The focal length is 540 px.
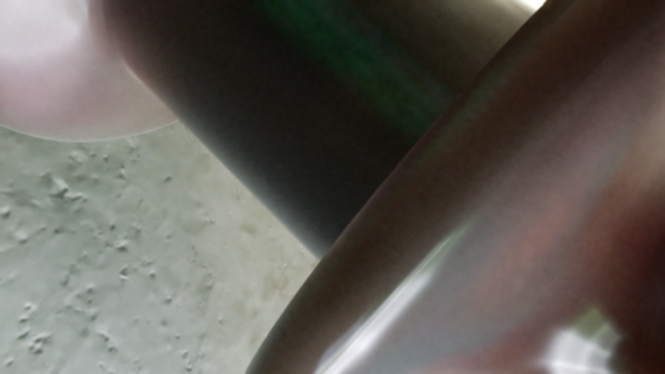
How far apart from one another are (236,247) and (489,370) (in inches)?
44.08

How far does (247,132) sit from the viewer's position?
10.0 centimetres

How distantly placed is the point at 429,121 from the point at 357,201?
18 millimetres

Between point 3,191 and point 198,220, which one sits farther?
point 198,220

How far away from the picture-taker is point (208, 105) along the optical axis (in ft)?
0.344

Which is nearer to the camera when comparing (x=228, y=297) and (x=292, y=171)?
(x=292, y=171)

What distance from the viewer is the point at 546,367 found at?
0.090 metres

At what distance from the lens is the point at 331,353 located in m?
0.059

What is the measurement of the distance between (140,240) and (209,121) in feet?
3.086

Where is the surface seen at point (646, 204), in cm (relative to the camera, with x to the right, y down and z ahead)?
(4.3, 0.2, 7.4)

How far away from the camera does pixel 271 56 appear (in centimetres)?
9.3

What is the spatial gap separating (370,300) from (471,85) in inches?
0.91

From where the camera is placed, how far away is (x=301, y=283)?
4.446ft

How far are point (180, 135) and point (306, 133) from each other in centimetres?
103.5

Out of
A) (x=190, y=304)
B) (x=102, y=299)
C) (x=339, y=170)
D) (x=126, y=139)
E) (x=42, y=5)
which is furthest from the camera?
(x=190, y=304)

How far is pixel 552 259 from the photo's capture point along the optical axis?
67 millimetres

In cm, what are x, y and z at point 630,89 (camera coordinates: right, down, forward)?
(2.9, -0.9, 5.3)

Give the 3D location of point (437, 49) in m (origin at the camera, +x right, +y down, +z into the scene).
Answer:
(0.016, -0.021, 0.084)

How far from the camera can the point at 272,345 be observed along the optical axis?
0.205 ft

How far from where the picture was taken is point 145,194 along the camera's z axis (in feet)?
3.284

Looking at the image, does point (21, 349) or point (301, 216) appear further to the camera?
point (21, 349)

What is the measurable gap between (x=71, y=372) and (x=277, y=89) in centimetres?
92.1

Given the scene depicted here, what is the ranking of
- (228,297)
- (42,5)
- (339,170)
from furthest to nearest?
(228,297)
(42,5)
(339,170)
